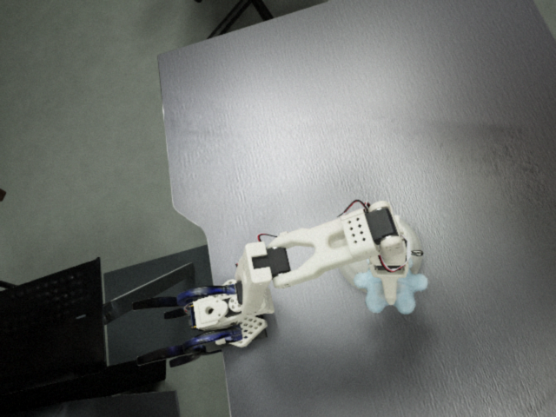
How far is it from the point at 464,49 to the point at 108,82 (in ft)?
5.202

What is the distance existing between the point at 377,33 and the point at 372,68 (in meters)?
0.082

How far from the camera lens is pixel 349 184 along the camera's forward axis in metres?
0.806

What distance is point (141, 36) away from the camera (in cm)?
203.7

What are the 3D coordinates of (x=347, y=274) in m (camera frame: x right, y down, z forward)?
(0.111, 0.105, 0.735)

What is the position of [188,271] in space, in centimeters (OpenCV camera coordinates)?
(-29.5, 20.9, 151.7)

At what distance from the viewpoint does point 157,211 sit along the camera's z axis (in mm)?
1706

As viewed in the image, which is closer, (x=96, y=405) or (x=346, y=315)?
(x=346, y=315)

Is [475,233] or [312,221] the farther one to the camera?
[312,221]

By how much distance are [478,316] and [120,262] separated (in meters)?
1.311

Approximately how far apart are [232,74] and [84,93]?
1.304m

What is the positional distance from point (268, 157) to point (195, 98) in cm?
21.9

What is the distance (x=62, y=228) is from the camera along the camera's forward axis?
69.66 inches

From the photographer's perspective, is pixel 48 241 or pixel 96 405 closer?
pixel 96 405

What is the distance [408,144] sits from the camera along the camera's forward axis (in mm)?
808

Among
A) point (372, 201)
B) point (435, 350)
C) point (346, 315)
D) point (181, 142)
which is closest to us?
point (435, 350)

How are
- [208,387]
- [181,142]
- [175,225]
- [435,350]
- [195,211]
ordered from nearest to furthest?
1. [435,350]
2. [195,211]
3. [181,142]
4. [208,387]
5. [175,225]

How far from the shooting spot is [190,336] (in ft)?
4.914

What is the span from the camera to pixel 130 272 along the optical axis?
5.333 ft

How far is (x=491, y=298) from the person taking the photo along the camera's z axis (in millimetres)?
693

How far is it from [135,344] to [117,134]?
85.3 centimetres

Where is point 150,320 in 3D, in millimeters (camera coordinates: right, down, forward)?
(-430, 377, 1547)

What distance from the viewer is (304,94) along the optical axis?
89.1 centimetres
